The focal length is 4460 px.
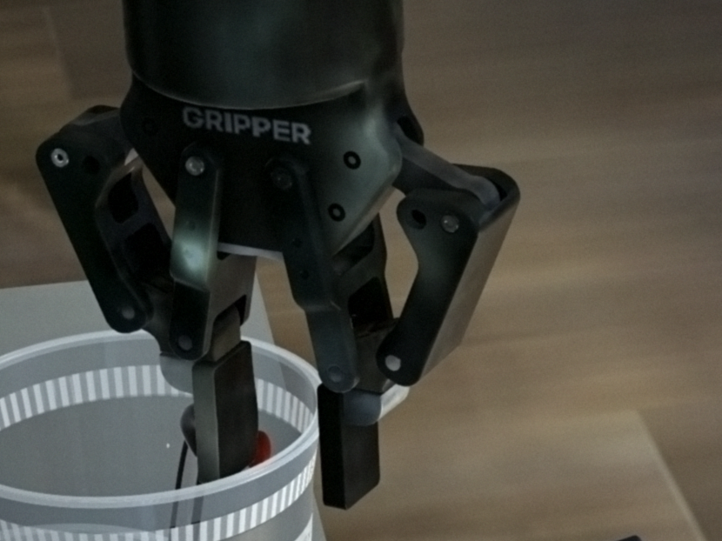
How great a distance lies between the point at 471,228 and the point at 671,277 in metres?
2.038

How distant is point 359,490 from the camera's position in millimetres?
1228

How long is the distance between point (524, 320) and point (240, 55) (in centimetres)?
199.3

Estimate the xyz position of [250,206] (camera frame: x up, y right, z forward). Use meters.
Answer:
(0.017, -0.030, 1.197)

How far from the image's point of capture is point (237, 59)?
115.0 cm

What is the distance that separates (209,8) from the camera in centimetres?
114.6

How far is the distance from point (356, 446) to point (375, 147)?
95 millimetres

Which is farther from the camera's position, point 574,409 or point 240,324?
point 574,409

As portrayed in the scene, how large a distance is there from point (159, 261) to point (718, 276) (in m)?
1.968

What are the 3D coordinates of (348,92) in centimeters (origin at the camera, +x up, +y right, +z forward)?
(4.6, -0.3, 116.4)

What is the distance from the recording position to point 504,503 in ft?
9.425

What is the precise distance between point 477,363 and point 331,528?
0.262 meters

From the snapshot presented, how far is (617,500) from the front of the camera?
2867 mm

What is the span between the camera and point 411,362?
3.898 ft

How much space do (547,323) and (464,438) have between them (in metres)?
0.191

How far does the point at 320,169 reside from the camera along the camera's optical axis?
1181 mm

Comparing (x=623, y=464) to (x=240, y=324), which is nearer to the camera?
(x=240, y=324)

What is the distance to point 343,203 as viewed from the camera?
1.182 meters

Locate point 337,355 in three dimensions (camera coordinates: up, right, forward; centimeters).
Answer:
(-2.3, -0.6, 119.9)

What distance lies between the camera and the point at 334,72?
3.795 feet

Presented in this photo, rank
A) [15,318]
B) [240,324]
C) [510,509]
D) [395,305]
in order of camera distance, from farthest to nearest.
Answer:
[395,305] > [510,509] > [15,318] > [240,324]

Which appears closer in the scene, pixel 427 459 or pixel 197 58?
pixel 197 58

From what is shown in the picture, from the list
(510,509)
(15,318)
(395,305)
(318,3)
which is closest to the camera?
(318,3)
